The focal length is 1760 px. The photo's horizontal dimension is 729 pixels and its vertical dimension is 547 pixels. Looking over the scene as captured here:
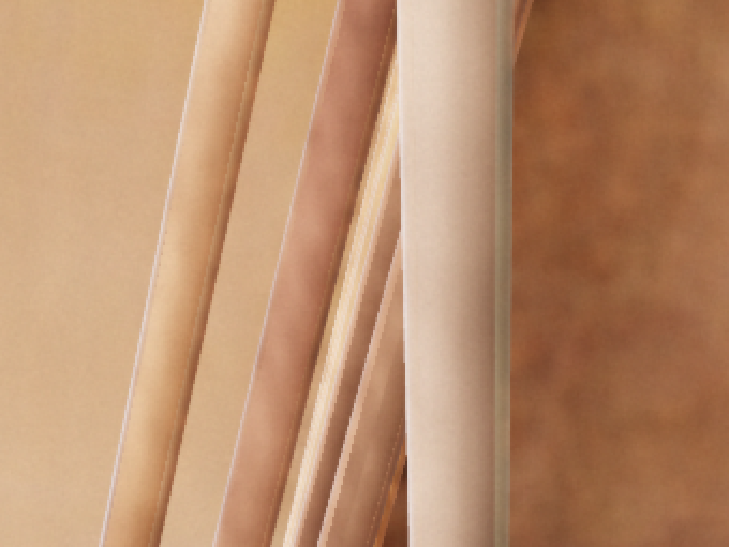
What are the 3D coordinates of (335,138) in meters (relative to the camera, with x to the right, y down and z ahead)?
(-0.002, -0.011, 0.140)

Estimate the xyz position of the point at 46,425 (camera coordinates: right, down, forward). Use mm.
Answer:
(-53, 25, 294)

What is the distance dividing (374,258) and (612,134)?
0.385ft

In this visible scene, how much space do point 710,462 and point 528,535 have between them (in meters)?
0.033

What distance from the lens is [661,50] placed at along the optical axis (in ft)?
0.862

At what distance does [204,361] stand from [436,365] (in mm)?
206

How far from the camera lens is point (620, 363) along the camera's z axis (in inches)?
11.21

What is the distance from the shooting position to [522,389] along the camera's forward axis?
0.288 metres

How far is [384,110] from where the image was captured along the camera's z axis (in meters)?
0.257

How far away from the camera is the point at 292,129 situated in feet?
0.888

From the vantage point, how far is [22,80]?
0.269 m

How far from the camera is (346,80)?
138 mm

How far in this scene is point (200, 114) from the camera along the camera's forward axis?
0.442 ft

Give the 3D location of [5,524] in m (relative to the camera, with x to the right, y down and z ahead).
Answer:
(-0.061, 0.043, 0.302)

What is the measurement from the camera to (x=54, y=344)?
0.944ft
